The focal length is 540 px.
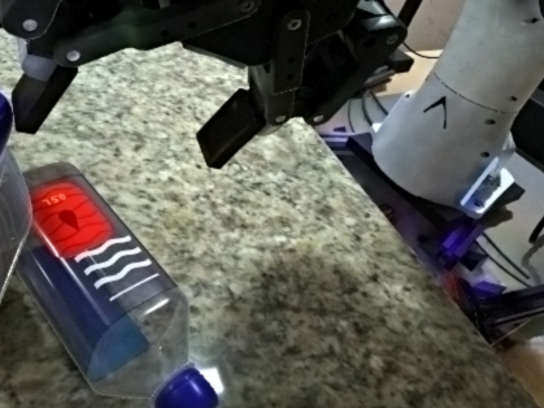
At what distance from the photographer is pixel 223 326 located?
38.9cm

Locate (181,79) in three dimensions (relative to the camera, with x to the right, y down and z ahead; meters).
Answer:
(-0.107, -0.145, 0.604)

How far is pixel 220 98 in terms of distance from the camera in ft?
1.99

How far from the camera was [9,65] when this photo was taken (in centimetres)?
50.4

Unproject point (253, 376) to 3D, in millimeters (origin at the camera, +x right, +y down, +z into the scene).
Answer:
(-16, 104, 373)

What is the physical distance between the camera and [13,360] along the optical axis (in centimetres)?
31.3

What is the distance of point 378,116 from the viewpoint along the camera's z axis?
37.96 inches

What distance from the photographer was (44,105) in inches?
7.01

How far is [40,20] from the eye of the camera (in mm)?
144

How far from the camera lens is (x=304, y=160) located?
0.57 meters

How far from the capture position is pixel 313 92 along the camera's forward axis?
24.4 centimetres

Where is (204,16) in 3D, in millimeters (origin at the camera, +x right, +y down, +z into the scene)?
(-21, -59, 161)
